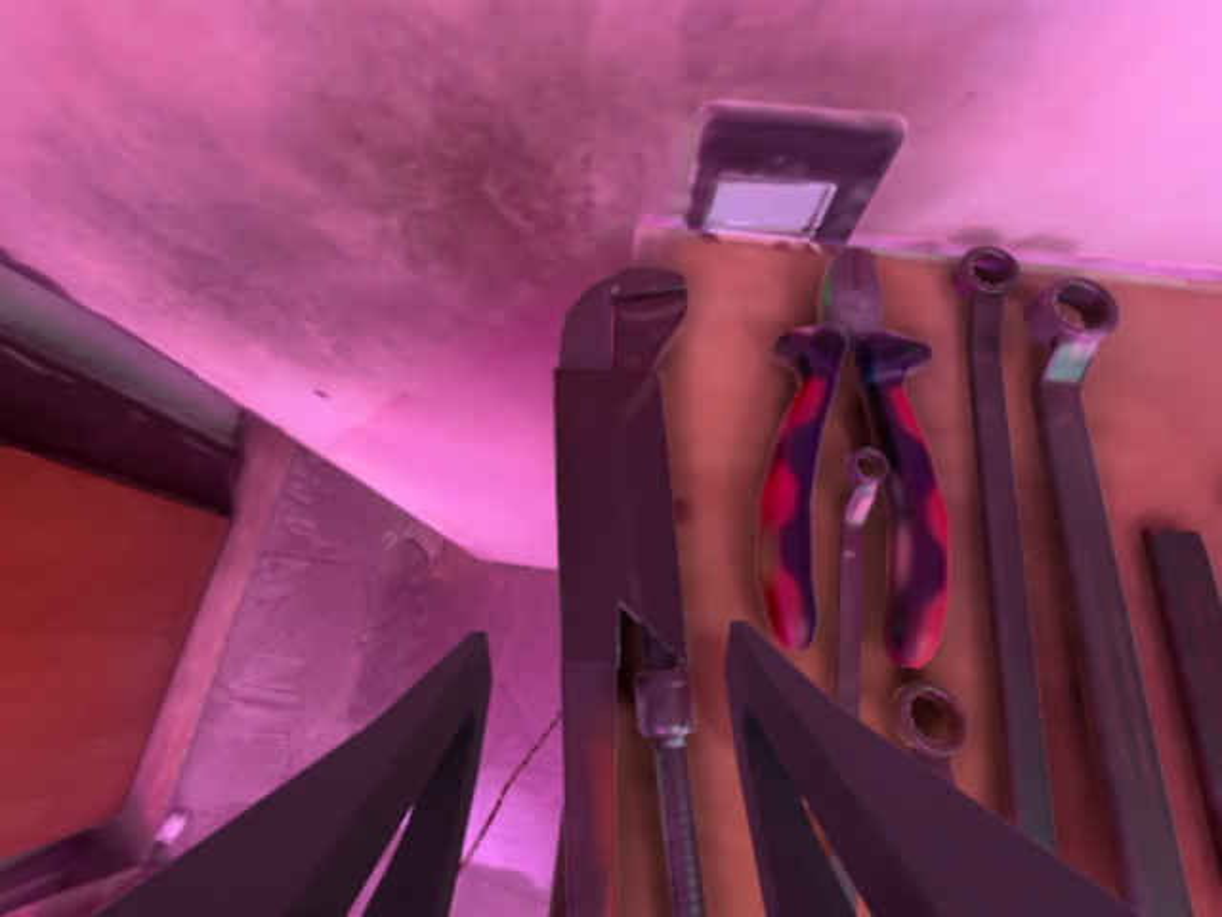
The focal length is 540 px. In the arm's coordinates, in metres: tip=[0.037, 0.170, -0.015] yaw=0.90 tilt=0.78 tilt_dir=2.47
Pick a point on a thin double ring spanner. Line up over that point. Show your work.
Thin double ring spanner: pixel (862, 490)
Spot straight below the gripper: (609, 648)
Error right in the image ≈ 0.082 m
Error up in the image ≈ 0.049 m
Image right, in the arm's axes = (cos(yaw), sin(yaw)) = (cos(0.90), sin(0.90)) = (0.622, 0.783)
Image up, in the arm's axes = (-sin(yaw), cos(yaw)) = (-0.783, 0.622)
Move = error right * image right + error up * image up = 0.082 * (0.622, 0.783) + 0.049 * (-0.783, 0.622) = (0.013, 0.095) m
Goal = tip + move = (0.037, 0.170) + (0.013, 0.095) = (0.050, 0.265) m
Length of the move = sqrt(0.013^2 + 0.095^2) = 0.096 m
Lined up before moving (within 0.02 m)? 0.096 >= 0.02, so no
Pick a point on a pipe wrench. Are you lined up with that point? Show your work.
Pipe wrench: pixel (602, 405)
Spot straight below the gripper: (609, 648)
Error right in the image ≈ -0.003 m
Error up in the image ≈ 0.077 m
Image right, in the arm's axes = (cos(yaw), sin(yaw)) = (cos(0.90), sin(0.90)) = (0.622, 0.783)
Image up, in the arm's axes = (-sin(yaw), cos(yaw)) = (-0.783, 0.622)
Move = error right * image right + error up * image up = -0.003 * (0.622, 0.783) + 0.077 * (-0.783, 0.622) = (-0.062, 0.046) m
Goal = tip + move = (0.037, 0.170) + (-0.062, 0.046) = (-0.025, 0.216) m
Length of the move = sqrt((-0.062)^2 + 0.046^2) = 0.077 m
Lined up (within 0.02 m)? 0.077 >= 0.02, so no
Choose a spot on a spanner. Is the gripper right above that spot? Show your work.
Spanner: pixel (995, 526)
Spot straight below the gripper: (609, 648)
Error right in the image ≈ 0.128 m
Error up in the image ≈ 0.039 m
Image right, in the arm's axes = (cos(yaw), sin(yaw)) = (cos(0.90), sin(0.90)) = (0.622, 0.783)
Image up, in the arm's axes = (-sin(yaw), cos(yaw)) = (-0.783, 0.622)
Move = error right * image right + error up * image up = 0.128 * (0.622, 0.783) + 0.039 * (-0.783, 0.622) = (0.049, 0.124) m
Goal = tip + move = (0.037, 0.170) + (0.049, 0.124) = (0.086, 0.294) m
Length of the move = sqrt(0.049^2 + 0.124^2) = 0.133 m
Lined up (within 0.02 m)? 0.133 >= 0.02, so no
